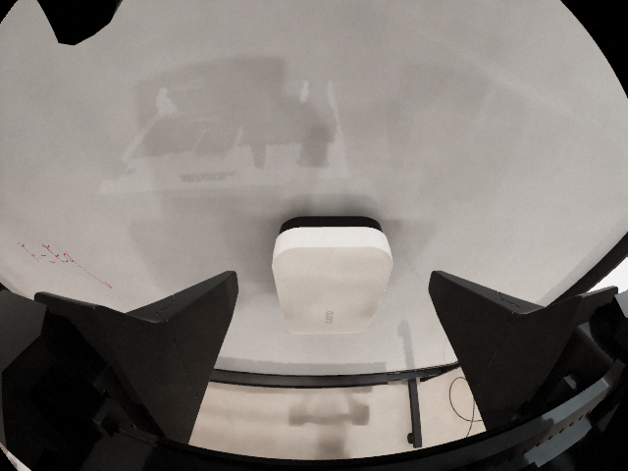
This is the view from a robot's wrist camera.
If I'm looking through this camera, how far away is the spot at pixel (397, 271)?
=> 0.183 m
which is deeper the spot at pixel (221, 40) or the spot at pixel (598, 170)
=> the spot at pixel (598, 170)
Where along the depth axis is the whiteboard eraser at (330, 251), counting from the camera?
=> 0.119 m
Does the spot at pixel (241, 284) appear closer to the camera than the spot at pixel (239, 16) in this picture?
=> no
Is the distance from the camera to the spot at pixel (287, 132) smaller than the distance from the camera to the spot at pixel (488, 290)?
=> no
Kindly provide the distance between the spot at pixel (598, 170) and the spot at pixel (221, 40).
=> 0.226 m
